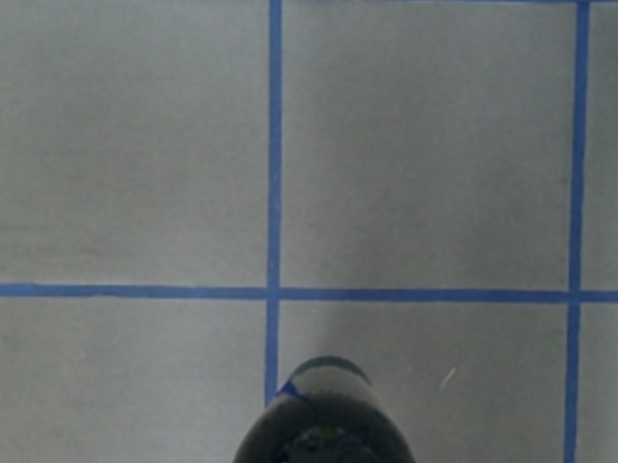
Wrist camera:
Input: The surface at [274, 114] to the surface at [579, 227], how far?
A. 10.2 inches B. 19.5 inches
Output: A
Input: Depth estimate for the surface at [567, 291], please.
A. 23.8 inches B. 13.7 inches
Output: B
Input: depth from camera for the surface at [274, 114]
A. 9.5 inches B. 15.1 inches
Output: B
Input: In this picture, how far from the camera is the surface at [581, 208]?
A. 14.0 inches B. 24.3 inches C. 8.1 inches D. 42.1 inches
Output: A
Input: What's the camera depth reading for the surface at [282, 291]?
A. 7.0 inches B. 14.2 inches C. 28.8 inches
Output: B
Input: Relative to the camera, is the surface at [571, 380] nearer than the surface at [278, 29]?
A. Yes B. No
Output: A
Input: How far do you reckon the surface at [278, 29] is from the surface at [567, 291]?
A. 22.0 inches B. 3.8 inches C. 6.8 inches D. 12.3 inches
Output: D
